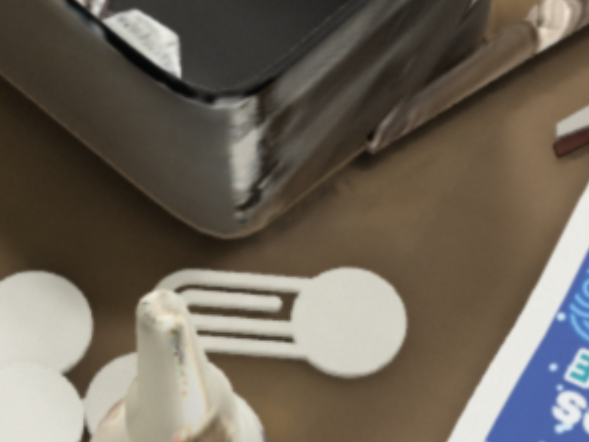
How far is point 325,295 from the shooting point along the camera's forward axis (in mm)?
588

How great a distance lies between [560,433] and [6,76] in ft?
0.63

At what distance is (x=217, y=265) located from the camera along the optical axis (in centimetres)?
59.5

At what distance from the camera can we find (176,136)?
54.3 cm

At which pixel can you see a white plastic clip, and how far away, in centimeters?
[357,329], 58.4 centimeters

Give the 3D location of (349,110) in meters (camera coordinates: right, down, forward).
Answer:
(0.014, -0.029, 0.577)

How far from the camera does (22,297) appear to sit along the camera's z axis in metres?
0.58

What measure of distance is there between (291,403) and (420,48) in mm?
100

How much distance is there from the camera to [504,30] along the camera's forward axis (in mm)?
616

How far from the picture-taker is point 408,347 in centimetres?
58.6

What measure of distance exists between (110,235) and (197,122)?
0.260 ft

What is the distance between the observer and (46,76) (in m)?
0.58

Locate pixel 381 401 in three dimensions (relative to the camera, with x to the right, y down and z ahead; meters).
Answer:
(0.023, 0.048, 0.579)

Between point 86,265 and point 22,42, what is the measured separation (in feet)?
0.21

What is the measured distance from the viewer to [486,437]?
510mm
